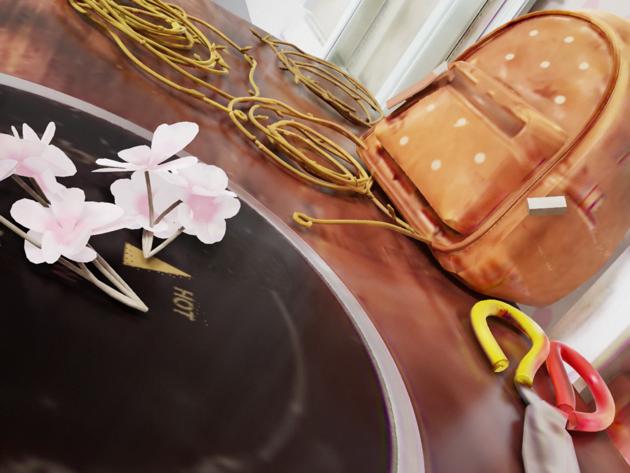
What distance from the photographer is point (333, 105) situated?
26.23 inches

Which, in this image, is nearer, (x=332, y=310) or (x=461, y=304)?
(x=332, y=310)

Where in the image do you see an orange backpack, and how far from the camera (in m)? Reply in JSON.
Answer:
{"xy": [501, 164], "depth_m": 0.447}

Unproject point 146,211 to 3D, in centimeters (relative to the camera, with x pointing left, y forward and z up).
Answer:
(7.9, 31.0, 1.2)

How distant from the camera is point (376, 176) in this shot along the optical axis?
53.6cm

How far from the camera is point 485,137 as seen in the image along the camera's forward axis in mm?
461

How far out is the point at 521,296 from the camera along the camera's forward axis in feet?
1.591

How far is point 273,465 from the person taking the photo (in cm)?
23.1

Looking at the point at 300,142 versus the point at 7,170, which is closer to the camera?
the point at 7,170

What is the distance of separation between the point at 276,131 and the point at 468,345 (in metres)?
0.208

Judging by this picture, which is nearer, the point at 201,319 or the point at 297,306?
the point at 201,319

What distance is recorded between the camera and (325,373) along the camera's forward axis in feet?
0.965

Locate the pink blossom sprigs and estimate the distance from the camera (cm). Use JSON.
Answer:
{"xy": [177, 193], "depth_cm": 30.8}

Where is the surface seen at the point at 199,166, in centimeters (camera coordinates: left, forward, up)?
(5.5, 31.8, 3.3)

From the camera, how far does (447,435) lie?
310 millimetres

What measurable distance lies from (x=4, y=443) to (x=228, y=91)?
0.400 meters

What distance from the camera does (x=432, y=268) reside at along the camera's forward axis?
18.77 inches

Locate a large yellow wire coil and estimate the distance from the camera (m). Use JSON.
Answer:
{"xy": [106, 11], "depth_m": 0.509}

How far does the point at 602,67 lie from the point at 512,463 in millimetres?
277

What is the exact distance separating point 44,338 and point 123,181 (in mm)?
112
